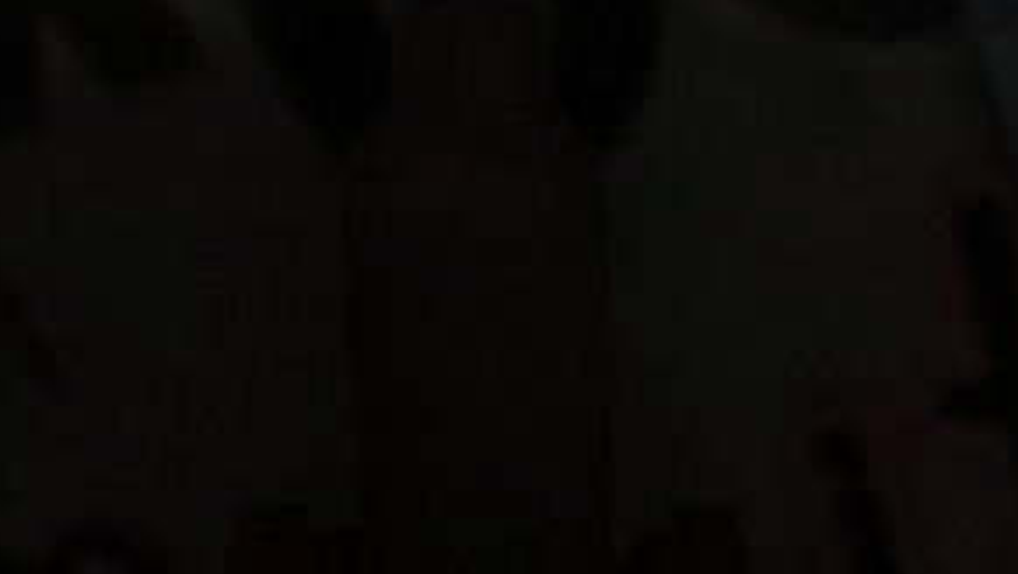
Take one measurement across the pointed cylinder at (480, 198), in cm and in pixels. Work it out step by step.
True span ≈ 1.5 cm
Endpoints: (339, 202), (608, 196)
Apparent span = √((608 - 339)² + (202 - 196)²) = 269 px
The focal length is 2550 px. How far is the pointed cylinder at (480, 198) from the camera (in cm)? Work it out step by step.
Depth = focal length · true span / apparent span = 2550 · 1.5 / 269 = 14.2 cm
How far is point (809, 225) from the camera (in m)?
0.162
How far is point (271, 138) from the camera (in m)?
0.160
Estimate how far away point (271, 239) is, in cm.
16.3
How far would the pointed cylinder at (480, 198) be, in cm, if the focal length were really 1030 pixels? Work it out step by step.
Depth = focal length · true span / apparent span = 1030 · 1.5 / 269 = 5.7 cm
